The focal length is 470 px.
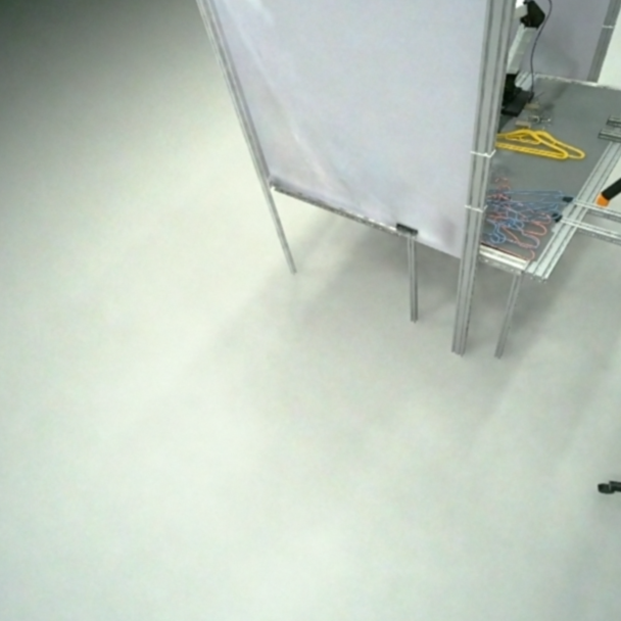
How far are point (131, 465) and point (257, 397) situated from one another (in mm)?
723

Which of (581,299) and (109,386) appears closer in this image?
(581,299)

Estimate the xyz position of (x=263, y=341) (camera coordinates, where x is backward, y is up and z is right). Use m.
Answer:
(-2.665, -0.178, -0.272)

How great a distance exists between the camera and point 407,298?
2.647 meters

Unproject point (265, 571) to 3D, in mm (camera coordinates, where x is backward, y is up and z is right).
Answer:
(-1985, -1105, -193)

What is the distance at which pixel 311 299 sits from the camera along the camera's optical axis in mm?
2773

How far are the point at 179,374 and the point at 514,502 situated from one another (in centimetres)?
178.7

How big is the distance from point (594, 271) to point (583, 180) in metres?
0.818

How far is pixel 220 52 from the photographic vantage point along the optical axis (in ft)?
5.965

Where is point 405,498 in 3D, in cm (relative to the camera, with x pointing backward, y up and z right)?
(-204.6, -82.0, 41.5)

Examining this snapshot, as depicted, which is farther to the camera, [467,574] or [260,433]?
[260,433]

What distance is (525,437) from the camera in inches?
82.63

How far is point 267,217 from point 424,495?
6.787ft

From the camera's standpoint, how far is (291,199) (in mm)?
3324

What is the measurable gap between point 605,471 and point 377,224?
1402mm

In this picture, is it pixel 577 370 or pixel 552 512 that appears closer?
pixel 552 512

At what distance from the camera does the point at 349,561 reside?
1.948 meters

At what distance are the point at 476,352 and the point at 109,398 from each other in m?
2.016

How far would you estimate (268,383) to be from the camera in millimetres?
2503

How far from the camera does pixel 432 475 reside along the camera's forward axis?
2.081 meters

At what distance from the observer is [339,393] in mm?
2390

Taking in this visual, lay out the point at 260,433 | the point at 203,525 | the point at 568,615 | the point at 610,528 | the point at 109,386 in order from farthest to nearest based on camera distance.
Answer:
the point at 109,386 > the point at 260,433 > the point at 203,525 > the point at 610,528 > the point at 568,615

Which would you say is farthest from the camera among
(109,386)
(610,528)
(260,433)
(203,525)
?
(109,386)
